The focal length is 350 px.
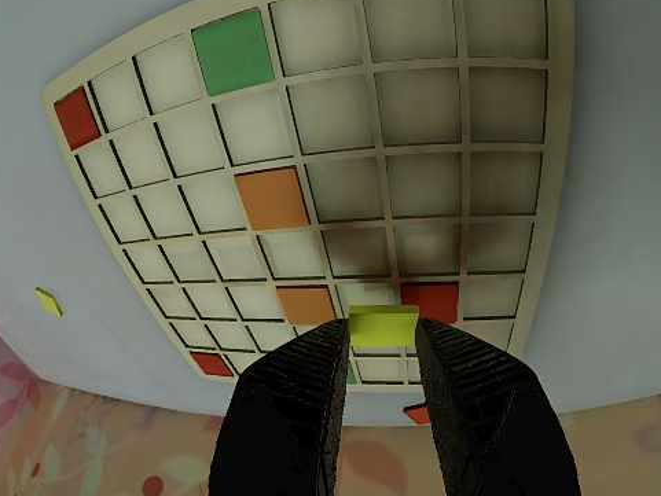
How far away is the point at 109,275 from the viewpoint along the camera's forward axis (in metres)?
0.20

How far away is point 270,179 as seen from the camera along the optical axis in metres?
0.13

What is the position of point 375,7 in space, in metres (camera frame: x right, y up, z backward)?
(0.012, 0.073, -0.089)

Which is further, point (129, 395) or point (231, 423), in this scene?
point (129, 395)

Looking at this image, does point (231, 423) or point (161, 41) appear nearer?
point (231, 423)

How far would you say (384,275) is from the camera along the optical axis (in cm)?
15.0

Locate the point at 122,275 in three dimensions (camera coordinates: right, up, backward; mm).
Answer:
(-131, -15, -194)

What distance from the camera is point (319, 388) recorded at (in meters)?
0.09

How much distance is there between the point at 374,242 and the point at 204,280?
92mm

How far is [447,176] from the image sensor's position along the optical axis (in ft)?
0.39

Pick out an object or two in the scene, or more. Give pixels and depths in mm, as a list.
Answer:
- orange tile (279, 209): 136 mm
- green tile (245, 46): 100 mm
- cream grid board (382, 132): 114 mm
- red tile (209, 359): 219 mm

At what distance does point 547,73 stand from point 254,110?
99mm

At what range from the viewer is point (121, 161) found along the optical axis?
140 millimetres

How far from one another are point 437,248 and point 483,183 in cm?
3.3

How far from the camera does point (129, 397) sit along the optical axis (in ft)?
1.10

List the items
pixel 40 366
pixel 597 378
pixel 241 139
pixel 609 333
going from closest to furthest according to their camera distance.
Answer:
pixel 241 139
pixel 609 333
pixel 597 378
pixel 40 366

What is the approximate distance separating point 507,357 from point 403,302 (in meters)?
0.07

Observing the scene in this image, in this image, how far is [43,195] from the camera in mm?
167
